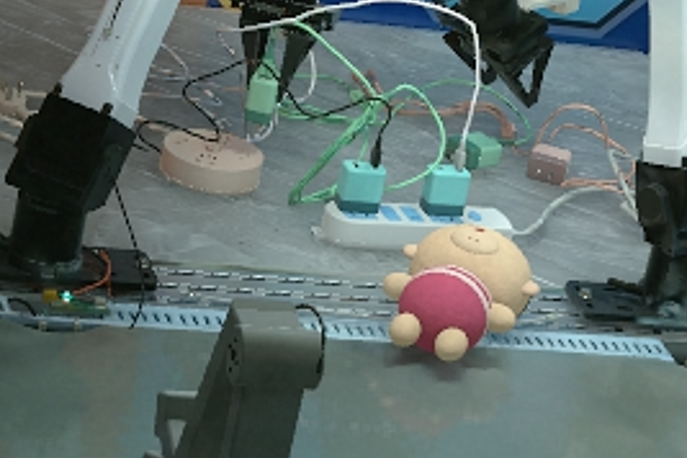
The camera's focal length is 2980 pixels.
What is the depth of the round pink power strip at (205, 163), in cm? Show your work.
Physical size ≈ 9.9 cm
Opposite edges: (159, 163), (261, 163)
Size in the image = 261 - 159 = 102 px
Distance from the camera = focal length · physical size / size in the image = 2980 · 9.9 / 102 = 289.2 cm
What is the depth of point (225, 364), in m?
1.906
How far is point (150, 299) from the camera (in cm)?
267.8
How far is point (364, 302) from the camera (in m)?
2.765
